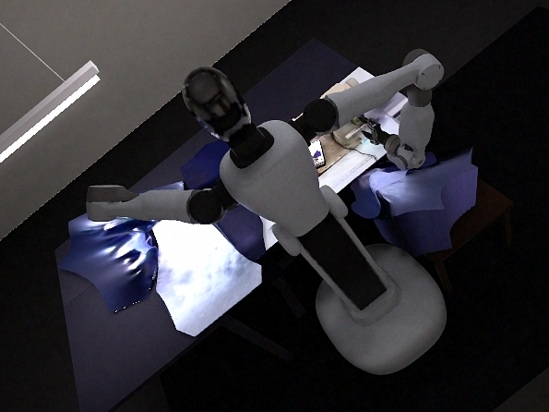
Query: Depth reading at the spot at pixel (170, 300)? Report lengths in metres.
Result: 1.84 m
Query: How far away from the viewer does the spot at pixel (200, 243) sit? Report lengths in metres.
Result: 1.93 m
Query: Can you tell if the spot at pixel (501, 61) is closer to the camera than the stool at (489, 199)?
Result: No
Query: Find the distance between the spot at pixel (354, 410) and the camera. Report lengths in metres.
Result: 2.01 m
